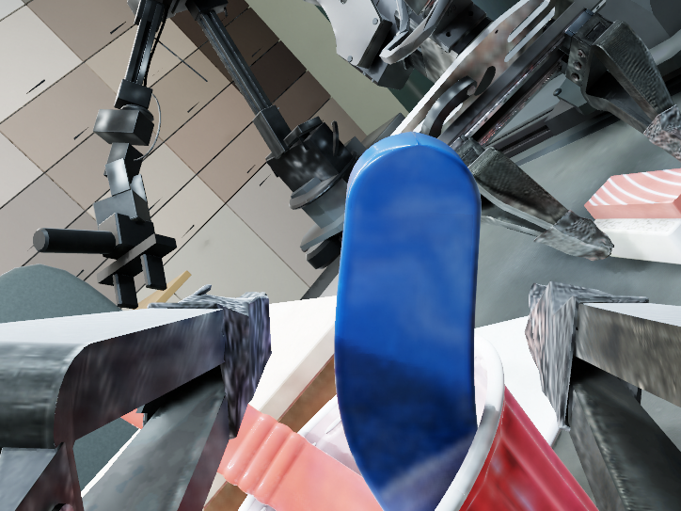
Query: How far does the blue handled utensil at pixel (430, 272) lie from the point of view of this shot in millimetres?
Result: Roughly 133 millimetres from the viewpoint.
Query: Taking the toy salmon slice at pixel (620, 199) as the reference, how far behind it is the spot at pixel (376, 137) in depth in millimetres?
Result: That's about 650 millimetres.
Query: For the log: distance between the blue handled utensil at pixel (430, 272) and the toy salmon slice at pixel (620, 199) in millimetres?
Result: The distance is about 271 millimetres.
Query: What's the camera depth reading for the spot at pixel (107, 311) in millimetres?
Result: Roughly 1231 millimetres from the viewpoint.
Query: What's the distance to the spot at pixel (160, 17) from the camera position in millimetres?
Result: Roughly 918 millimetres from the viewpoint.
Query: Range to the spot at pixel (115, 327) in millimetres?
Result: About 93 millimetres.
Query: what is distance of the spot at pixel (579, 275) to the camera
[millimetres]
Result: Its depth is about 415 millimetres.
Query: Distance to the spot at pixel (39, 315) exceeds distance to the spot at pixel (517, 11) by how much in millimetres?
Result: About 808 millimetres further away.
